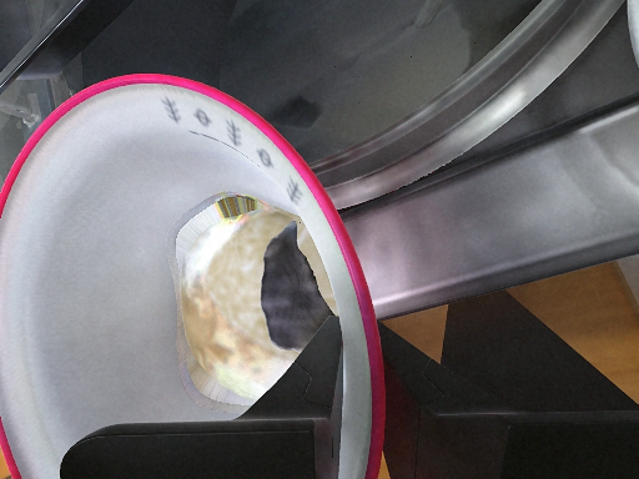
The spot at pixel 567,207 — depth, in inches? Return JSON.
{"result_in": 7.4}
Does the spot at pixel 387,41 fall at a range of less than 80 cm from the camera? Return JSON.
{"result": true}
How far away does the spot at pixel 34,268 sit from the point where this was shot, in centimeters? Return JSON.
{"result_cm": 15.2}
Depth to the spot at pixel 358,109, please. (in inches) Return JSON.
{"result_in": 18.0}
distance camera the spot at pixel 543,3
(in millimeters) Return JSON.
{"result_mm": 153}
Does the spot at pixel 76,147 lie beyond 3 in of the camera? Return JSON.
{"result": true}
